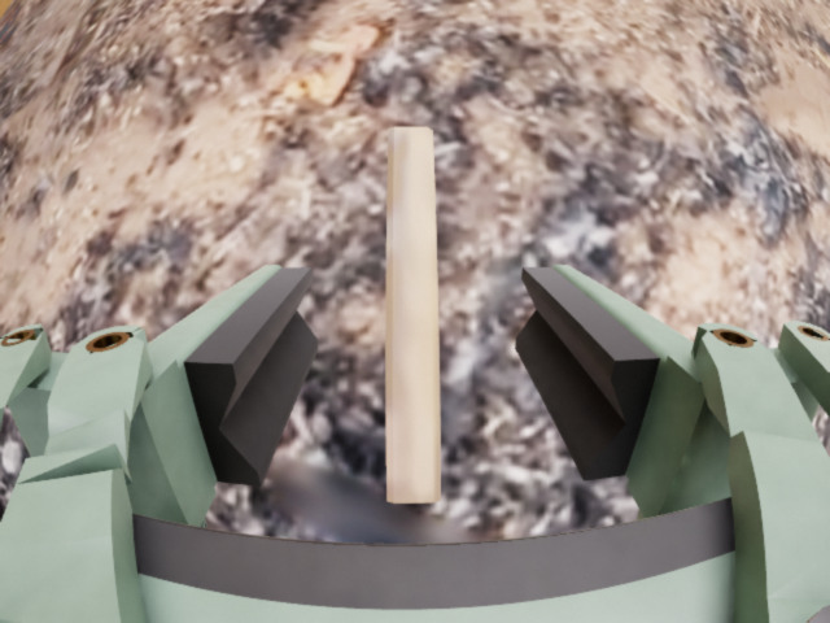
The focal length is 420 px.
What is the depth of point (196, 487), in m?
0.05
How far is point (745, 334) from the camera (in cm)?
4.4
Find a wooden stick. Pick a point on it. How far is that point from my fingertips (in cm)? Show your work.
Where the fingertips would meet: at (417, 304), depth ~ 10.3 cm
Wooden stick: at (407, 162), depth ~ 12.7 cm
Forward = object depth - fingertip depth = 12.7 - 10.3 = 2.4 cm
Right of the fingertips ~ -0.3 cm
Down from the fingertips ~ -4.5 cm
Straight-line distance = sqrt(forward**2 + right**2 + down**2) = sqrt(2.4**2 + (-0.3)**2 + (-4.5)**2) = 5.1 cm
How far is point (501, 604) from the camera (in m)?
0.02
